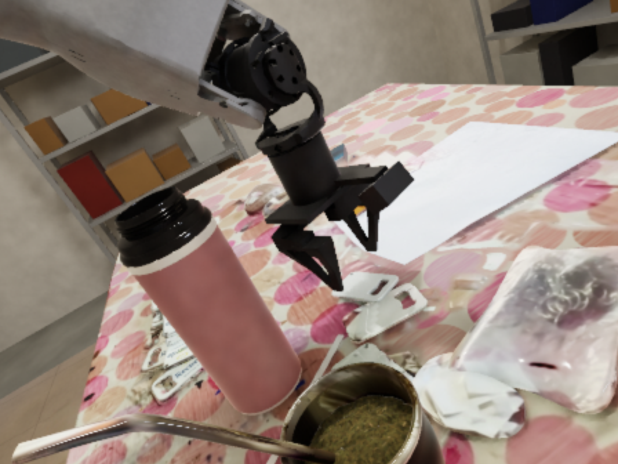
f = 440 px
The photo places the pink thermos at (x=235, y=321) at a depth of 35.7 centimeters.
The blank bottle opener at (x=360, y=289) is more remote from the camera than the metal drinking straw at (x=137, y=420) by 29.0 centimeters.
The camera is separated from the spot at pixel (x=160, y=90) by 37.9 centimeters.
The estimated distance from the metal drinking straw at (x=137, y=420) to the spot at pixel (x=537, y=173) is 52.1 centimeters.
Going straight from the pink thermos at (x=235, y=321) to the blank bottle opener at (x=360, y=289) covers 17.1 centimeters.
